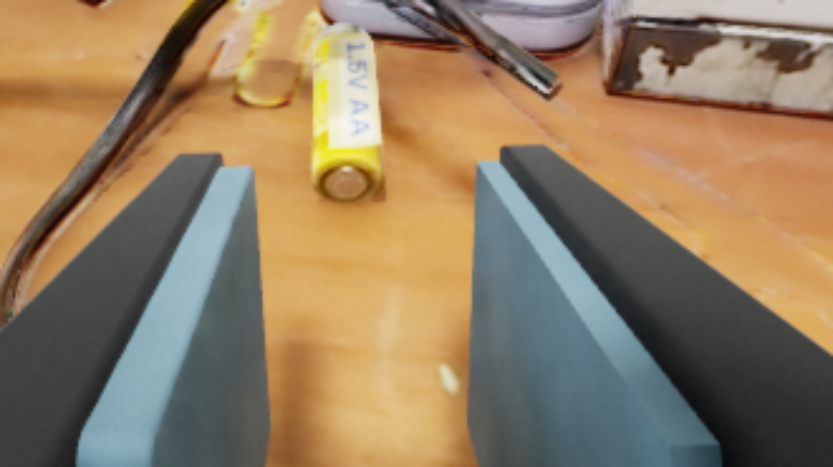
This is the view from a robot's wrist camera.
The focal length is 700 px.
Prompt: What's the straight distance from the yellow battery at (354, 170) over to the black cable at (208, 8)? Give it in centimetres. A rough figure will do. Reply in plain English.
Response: In the real scene, the yellow battery at (354, 170) and the black cable at (208, 8) are separated by 5 centimetres, point to point.

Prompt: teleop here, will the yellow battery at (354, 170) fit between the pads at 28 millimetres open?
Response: Yes.

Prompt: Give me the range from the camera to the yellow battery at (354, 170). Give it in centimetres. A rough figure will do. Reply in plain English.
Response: From the viewpoint of this photo, the yellow battery at (354, 170) is 13 centimetres away.

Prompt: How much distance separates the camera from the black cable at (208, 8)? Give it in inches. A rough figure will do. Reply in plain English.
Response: Looking through the camera, the black cable at (208, 8) is about 6 inches away.

